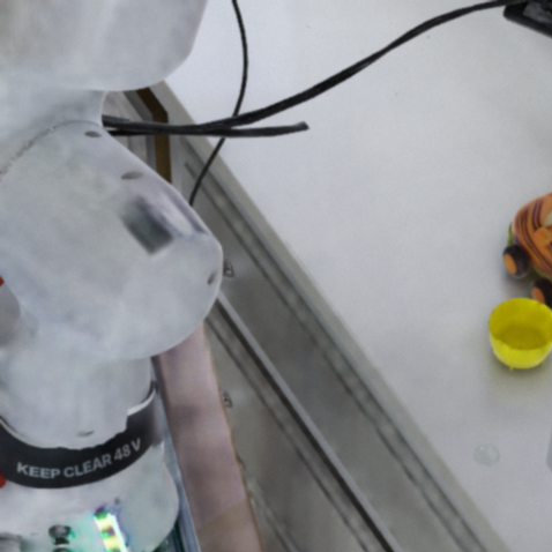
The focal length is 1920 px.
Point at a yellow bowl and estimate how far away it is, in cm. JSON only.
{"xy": [519, 327], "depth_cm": 163.4}
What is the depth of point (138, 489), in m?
1.39
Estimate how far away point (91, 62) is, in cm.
108.8
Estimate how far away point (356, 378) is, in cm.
171.2
